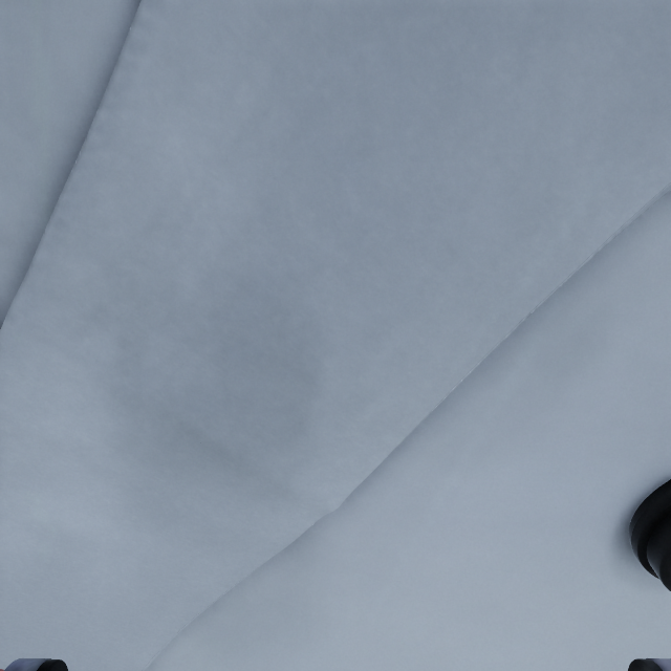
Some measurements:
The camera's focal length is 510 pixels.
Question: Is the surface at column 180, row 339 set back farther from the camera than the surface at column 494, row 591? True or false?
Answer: false

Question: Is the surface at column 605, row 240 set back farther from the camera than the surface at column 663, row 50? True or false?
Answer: true

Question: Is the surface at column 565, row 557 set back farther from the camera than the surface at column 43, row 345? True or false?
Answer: true

